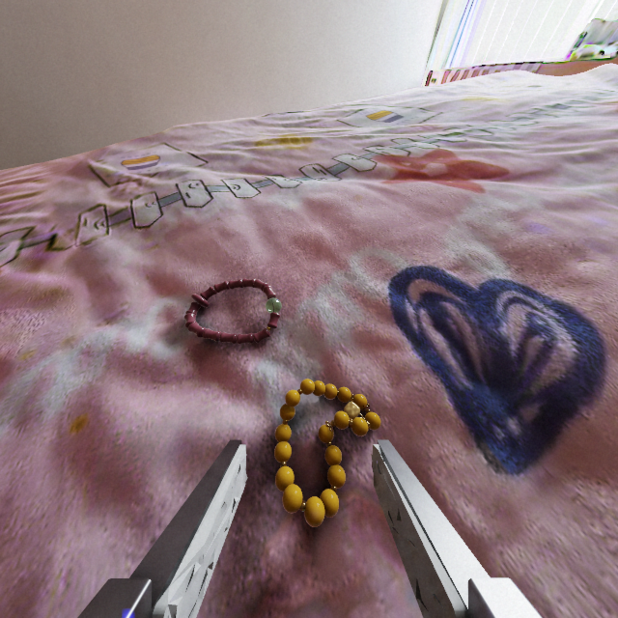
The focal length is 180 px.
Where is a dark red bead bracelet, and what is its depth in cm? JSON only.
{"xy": [272, 303], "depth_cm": 12.9}
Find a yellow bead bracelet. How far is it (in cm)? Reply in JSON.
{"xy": [330, 498], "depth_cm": 7.5}
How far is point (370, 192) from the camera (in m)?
0.228
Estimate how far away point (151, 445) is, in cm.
9.2
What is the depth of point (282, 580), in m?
0.071
